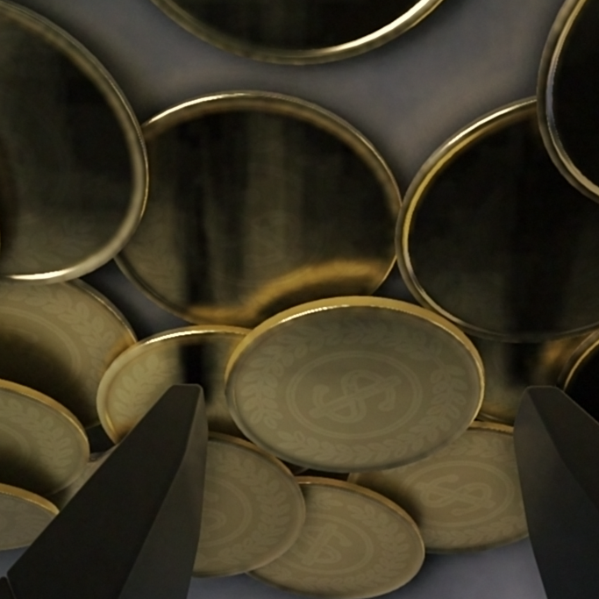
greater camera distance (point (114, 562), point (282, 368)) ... point (282, 368)
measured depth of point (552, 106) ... 7.4 centimetres
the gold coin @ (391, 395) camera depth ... 10.3 centimetres
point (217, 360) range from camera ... 10.2 centimetres
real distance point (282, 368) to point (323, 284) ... 1.2 centimetres
